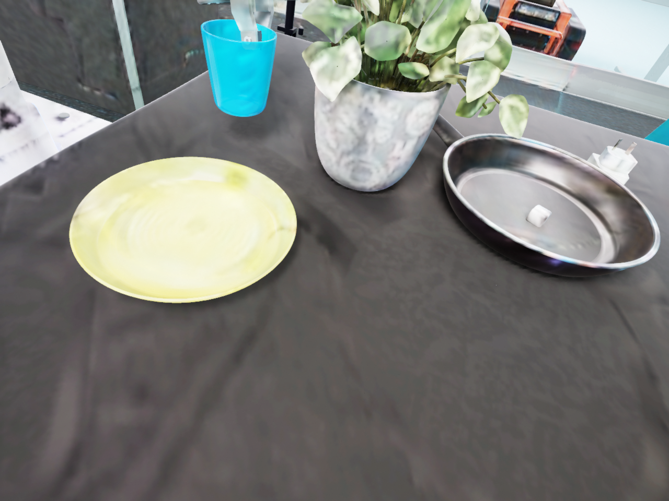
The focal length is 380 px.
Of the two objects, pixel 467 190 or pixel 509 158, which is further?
pixel 509 158

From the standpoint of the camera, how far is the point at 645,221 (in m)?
0.423

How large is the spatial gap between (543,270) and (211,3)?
0.422 m

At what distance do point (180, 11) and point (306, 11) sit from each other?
145.1cm

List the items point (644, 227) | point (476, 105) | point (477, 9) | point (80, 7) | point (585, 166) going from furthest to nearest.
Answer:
point (80, 7) > point (585, 166) > point (644, 227) > point (476, 105) > point (477, 9)

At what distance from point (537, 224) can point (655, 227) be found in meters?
0.113

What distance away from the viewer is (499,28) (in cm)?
36.2

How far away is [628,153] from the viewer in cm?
51.7

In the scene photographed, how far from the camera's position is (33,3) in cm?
129.0

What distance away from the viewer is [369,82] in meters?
0.383

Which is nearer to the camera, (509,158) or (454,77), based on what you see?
(454,77)

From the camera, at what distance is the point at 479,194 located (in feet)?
1.526

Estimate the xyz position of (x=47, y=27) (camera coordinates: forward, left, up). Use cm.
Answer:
(133.6, 99.6, 77.5)

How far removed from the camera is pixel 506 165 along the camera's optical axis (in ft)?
1.700

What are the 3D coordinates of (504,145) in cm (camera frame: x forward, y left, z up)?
(51.1, -22.6, 13.9)

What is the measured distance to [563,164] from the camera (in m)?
0.504

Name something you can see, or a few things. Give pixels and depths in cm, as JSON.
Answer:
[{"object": "green plant", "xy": [389, 84], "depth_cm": 39.5}, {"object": "blue cup", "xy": [230, 70], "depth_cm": 38.6}, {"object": "small white die", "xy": [540, 216], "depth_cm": 42.8}, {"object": "yellow plate", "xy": [149, 236], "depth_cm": 33.5}, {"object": "pan", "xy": [602, 231], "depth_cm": 45.2}]

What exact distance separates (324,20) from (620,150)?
0.457m
